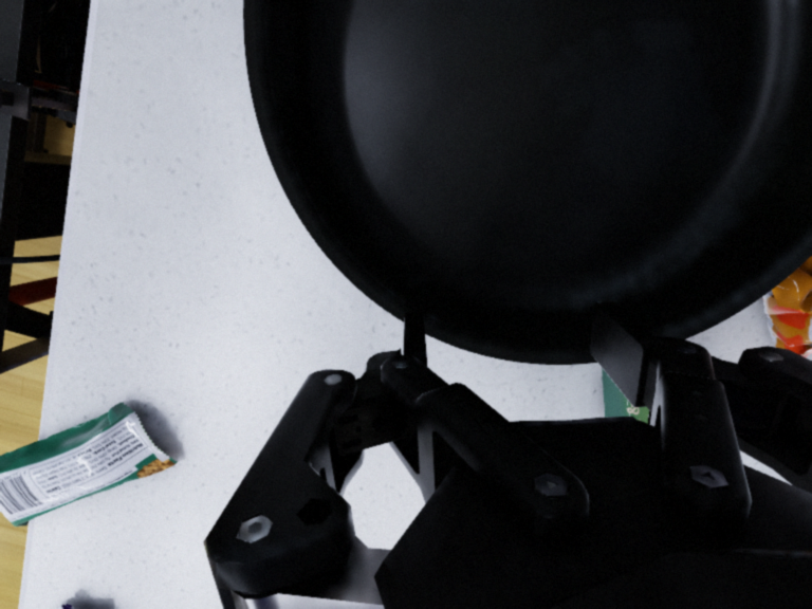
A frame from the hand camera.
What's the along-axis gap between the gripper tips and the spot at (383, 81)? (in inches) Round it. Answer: Roughly 4 in
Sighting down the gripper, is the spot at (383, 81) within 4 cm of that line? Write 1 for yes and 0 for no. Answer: 0
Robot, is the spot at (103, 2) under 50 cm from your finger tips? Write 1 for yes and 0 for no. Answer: 1
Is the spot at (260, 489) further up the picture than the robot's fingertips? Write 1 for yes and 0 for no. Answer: 0
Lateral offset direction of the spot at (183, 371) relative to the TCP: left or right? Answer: Left
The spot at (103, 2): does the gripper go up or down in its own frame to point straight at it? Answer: Up
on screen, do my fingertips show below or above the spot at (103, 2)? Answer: Below
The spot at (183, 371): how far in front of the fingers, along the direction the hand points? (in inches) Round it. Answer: Roughly 4 in
